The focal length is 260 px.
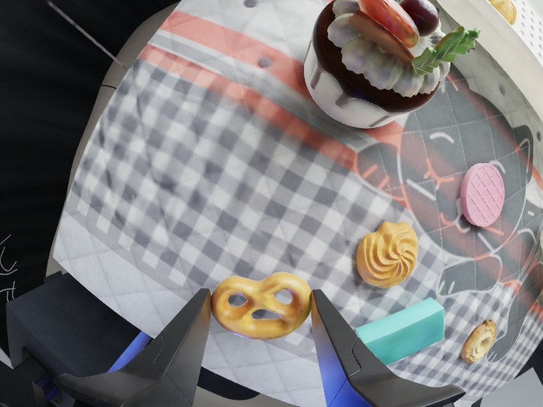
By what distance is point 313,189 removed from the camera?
0.460ft

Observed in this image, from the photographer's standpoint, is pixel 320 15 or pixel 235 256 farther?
pixel 235 256

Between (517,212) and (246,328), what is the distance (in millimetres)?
221

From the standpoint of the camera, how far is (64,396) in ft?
0.548

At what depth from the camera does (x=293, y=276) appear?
112mm

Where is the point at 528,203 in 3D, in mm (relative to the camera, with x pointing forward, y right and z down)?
(139, 220, 0)

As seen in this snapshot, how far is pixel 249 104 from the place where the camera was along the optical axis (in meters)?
0.136

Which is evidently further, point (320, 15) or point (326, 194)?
point (326, 194)

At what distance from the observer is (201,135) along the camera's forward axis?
138mm

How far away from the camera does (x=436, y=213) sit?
0.141 metres

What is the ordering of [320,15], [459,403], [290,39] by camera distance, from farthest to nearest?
1. [459,403]
2. [290,39]
3. [320,15]

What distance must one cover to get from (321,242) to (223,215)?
0.189 feet

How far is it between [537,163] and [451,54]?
7.30 inches

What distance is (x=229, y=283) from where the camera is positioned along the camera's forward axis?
0.111m

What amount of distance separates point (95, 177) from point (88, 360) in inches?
8.19

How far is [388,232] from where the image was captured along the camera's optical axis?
0.132 metres

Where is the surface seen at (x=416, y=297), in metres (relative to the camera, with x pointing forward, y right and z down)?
(0.146, 0.099, 0.064)
